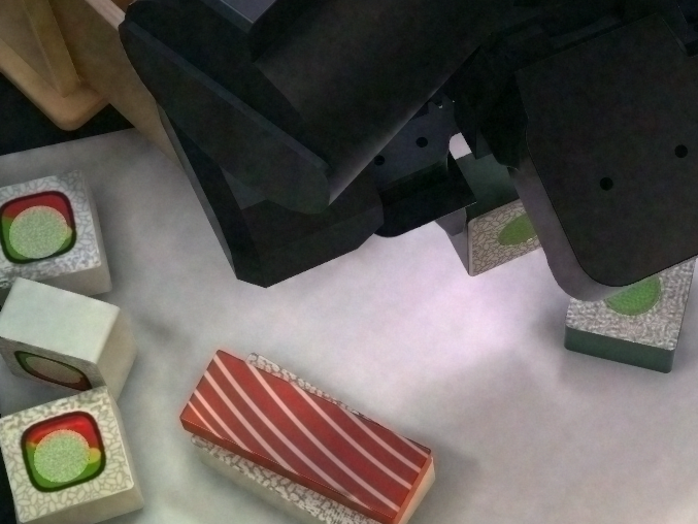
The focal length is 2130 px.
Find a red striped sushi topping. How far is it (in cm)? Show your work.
Pixel: (260, 426)
Edges: (197, 386), (415, 490)
Size in the image = √((415 - 197)² + (490 - 386)²) = 242 px
Actual size ≈ 7.7 cm
Distance = focal length × actual size / size in the image = 2130 × 7.7 / 242 = 67.8 cm
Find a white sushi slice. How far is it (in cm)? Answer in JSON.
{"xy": [56, 321], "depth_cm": 67.1}
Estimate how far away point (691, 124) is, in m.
0.506
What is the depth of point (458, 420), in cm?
70.0
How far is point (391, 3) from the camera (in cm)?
42.0
